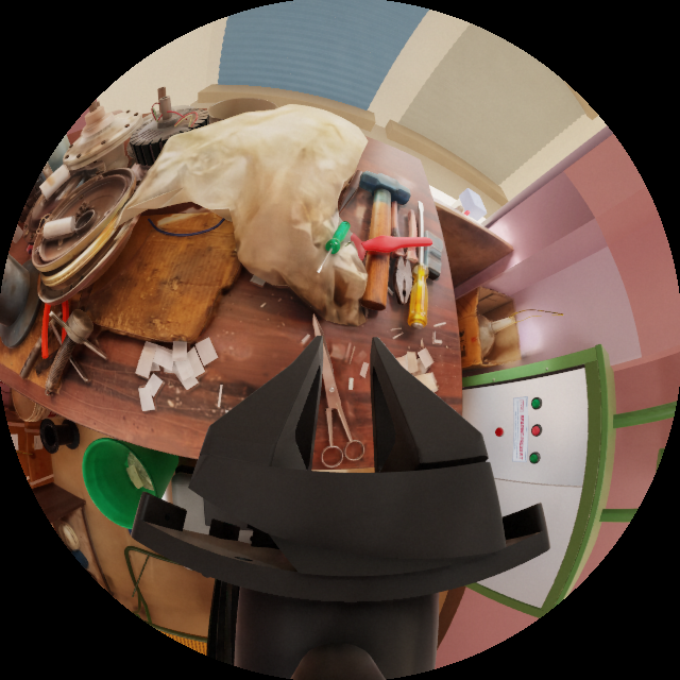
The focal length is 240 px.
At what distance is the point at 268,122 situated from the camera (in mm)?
180

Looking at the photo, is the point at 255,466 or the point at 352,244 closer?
the point at 255,466

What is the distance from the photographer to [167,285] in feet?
0.728

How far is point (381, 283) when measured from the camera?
30.1cm

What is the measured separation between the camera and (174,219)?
0.788 ft

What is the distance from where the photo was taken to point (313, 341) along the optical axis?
0.350ft

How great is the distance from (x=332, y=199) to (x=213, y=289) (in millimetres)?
177

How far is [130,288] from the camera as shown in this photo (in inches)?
7.98

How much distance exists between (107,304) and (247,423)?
301 millimetres

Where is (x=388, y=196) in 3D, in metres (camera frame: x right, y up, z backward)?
(0.084, 0.251, -0.354)

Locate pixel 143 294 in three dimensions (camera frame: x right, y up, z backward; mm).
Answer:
(-232, 53, -209)

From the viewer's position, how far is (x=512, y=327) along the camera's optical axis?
839 mm

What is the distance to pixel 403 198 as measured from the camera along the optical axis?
36.9 centimetres

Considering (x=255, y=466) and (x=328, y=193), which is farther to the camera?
(x=328, y=193)

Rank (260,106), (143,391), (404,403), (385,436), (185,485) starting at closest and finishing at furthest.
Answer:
(404,403)
(385,436)
(143,391)
(260,106)
(185,485)

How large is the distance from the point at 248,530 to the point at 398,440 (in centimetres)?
95.1

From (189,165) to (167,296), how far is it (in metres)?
0.150
